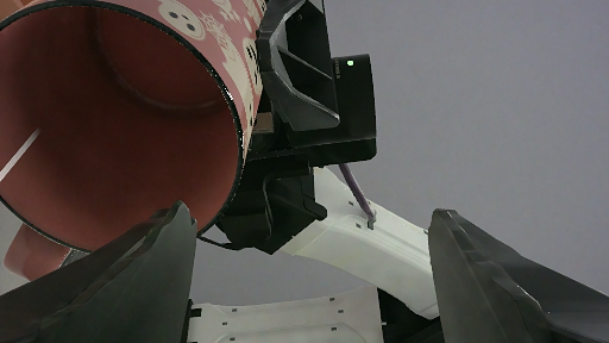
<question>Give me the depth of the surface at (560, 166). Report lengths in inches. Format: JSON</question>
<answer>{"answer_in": 36.6}</answer>
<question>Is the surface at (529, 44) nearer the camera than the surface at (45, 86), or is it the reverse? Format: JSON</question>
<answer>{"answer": "surface at (45, 86)"}</answer>
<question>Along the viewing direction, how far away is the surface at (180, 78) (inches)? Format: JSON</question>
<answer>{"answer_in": 11.7}</answer>
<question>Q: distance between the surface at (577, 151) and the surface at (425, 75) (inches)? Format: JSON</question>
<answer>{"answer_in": 10.2}</answer>
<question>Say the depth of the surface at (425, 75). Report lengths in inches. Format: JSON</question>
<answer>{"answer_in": 34.6}</answer>
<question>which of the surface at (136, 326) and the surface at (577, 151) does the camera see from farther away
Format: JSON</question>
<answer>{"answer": "surface at (577, 151)"}</answer>
